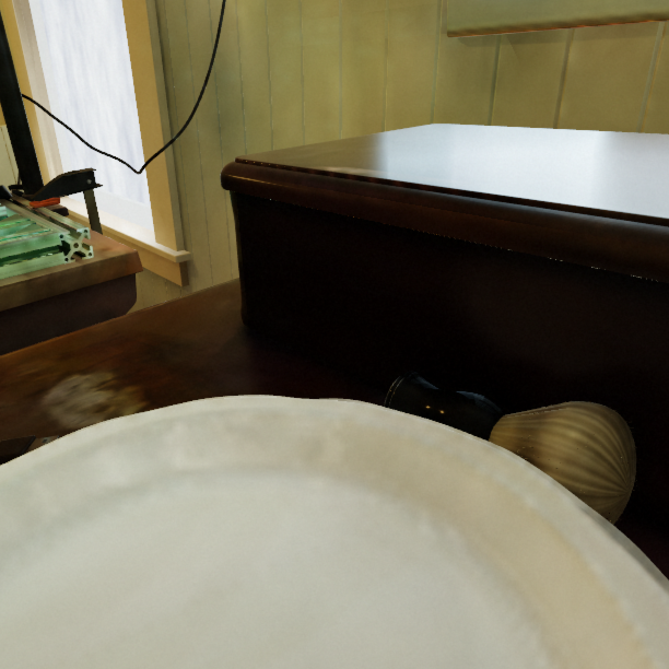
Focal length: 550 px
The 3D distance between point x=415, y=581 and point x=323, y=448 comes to 3 inches.
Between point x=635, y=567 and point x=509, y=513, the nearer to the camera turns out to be point x=635, y=567.
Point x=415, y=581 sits 7 inches from the camera.
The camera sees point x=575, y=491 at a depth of 8 inches.
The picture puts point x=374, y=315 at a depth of 12 inches.
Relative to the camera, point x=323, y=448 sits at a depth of 9 inches.
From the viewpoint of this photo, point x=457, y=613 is 7 inches away.
